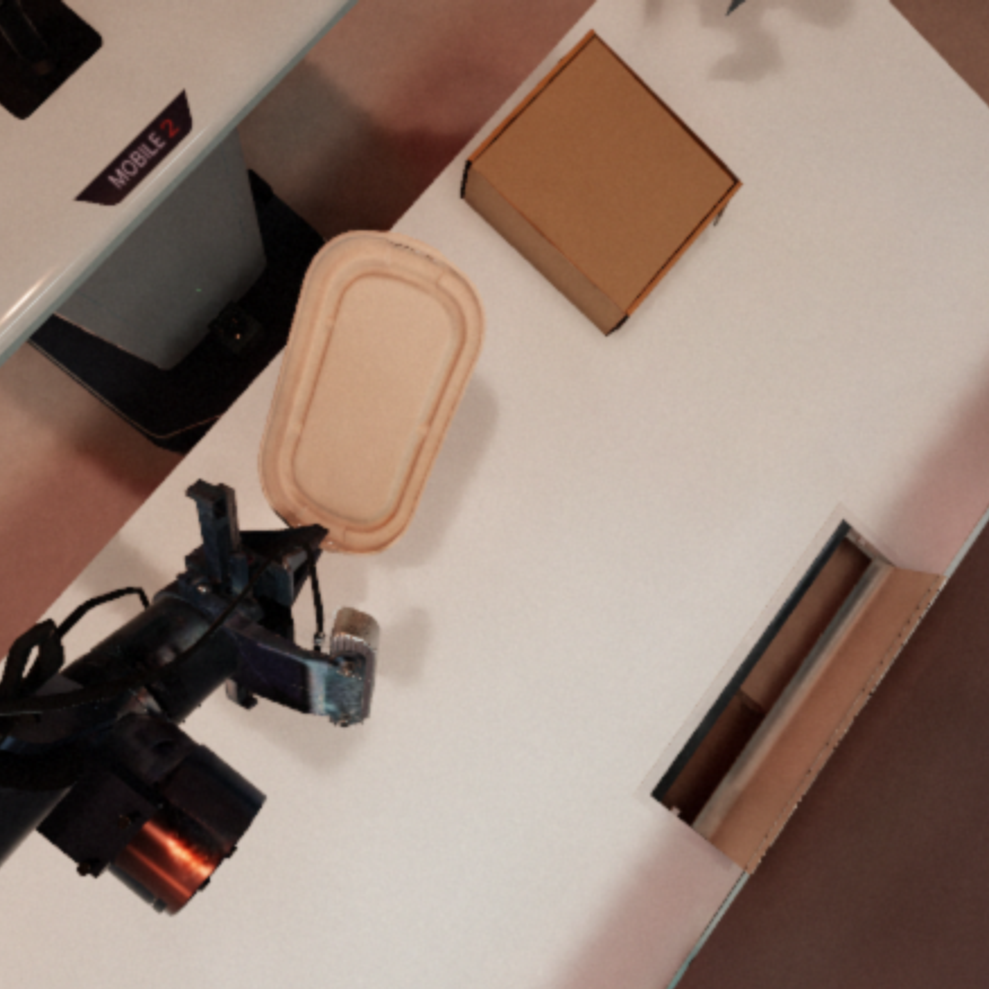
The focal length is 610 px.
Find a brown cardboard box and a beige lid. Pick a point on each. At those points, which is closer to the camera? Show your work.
Brown cardboard box: pixel (599, 125), depth ~ 57.7 cm
Beige lid: pixel (382, 317), depth ~ 38.3 cm
Compare the depths: 38.3 < 57.7
Answer: beige lid
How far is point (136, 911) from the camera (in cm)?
54.4
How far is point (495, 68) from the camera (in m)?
1.404
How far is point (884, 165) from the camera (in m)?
0.698
